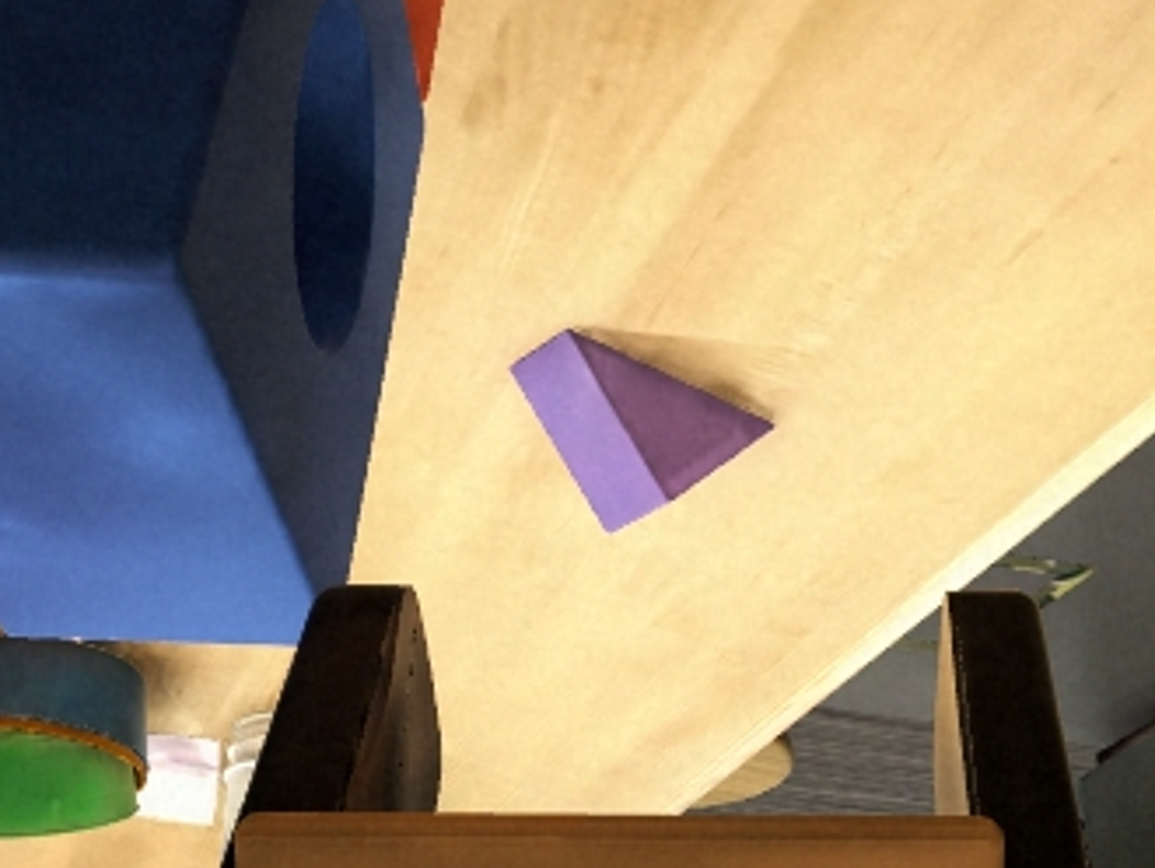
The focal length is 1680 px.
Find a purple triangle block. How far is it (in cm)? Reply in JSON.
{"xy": [666, 446], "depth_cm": 62.8}
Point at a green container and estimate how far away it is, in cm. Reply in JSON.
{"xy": [12, 785], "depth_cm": 80.1}
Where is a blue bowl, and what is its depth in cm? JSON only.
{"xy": [71, 684], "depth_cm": 83.8}
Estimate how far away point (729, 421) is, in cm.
65.7
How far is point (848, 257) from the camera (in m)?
0.581
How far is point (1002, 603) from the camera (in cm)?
12.3
